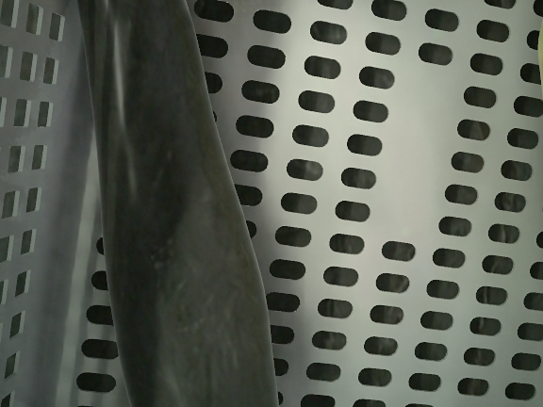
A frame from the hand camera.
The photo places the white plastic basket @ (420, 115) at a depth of 23.4 cm.
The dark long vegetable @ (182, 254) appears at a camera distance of 19.7 cm.
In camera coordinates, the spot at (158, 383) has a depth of 20.2 cm.
